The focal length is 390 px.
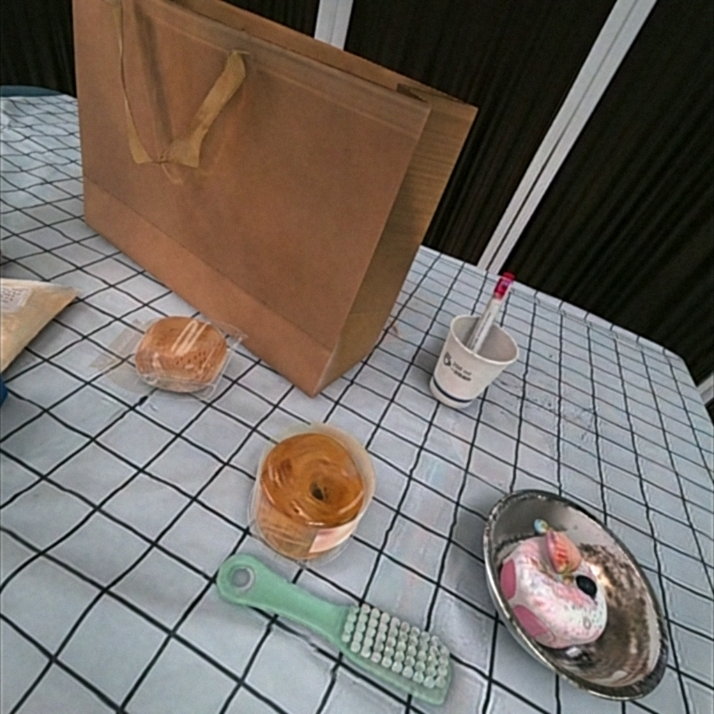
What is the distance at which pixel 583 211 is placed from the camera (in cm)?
83.5

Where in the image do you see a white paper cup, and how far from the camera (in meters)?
[460, 376], 0.409 meters

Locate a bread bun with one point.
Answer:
(174,360)

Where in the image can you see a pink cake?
[570,595]

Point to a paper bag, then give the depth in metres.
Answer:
(203, 115), 0.301 metres

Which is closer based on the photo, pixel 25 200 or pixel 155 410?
pixel 155 410

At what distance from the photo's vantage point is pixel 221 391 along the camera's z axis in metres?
0.376

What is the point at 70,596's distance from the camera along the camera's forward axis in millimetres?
226

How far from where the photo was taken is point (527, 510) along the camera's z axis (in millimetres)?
332

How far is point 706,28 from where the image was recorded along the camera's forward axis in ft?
2.075

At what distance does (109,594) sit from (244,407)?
0.556 feet

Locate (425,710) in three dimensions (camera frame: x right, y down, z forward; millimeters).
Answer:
(42, 216, 240)

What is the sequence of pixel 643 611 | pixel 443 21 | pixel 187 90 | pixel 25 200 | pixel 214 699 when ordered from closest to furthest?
pixel 214 699
pixel 643 611
pixel 187 90
pixel 25 200
pixel 443 21

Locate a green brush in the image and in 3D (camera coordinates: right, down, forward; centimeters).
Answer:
(390, 643), at (2.1, 18.0, 24.7)

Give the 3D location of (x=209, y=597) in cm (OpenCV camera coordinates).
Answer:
(-9.4, 15.4, 25.2)

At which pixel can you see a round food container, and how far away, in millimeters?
(323,493), 257 millimeters

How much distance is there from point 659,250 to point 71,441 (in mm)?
1017

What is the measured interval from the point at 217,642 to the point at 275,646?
0.034 m

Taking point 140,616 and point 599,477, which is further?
point 599,477

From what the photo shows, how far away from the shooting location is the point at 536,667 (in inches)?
10.82

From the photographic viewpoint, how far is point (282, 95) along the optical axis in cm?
28.4

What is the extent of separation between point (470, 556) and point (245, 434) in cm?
21.5

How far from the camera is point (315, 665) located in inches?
9.38
